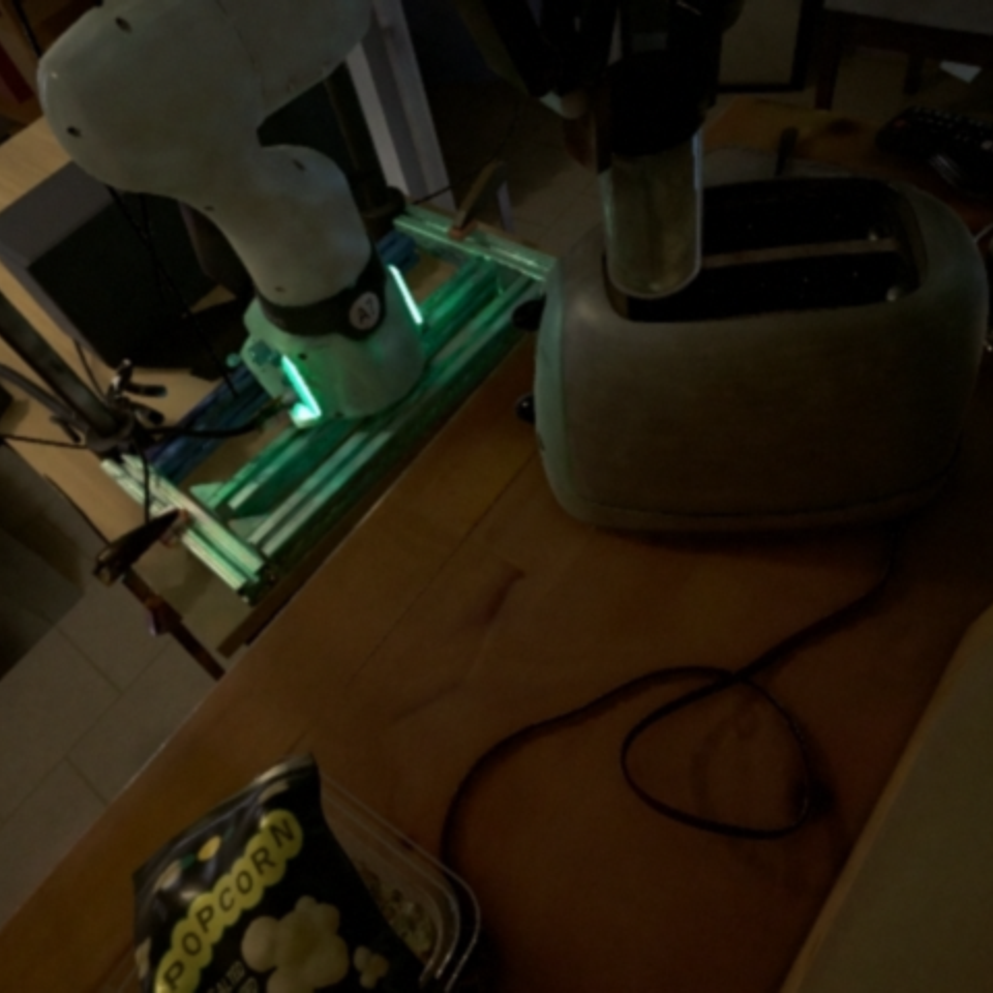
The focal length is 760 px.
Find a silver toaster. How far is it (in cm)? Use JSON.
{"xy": [706, 410], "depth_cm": 43.1}
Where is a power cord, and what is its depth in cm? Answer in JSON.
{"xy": [735, 677], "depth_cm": 47.1}
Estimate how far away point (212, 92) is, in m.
0.51
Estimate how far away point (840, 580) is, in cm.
50.3
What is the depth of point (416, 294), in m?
0.95
